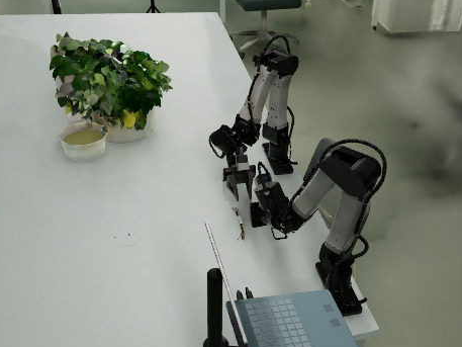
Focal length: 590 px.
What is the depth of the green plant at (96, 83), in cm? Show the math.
Real size ≈ 38.0 cm
Edge pixels: (50, 63), (154, 109)
Size in the image = √((154 - 50)² + (109 - 63)²) = 114 px
Depth = focal length × real size / size in the image = 590 × 38.0 / 114 = 196.7 cm
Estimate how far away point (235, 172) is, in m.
1.82
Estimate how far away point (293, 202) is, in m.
1.52
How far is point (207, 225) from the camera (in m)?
1.18
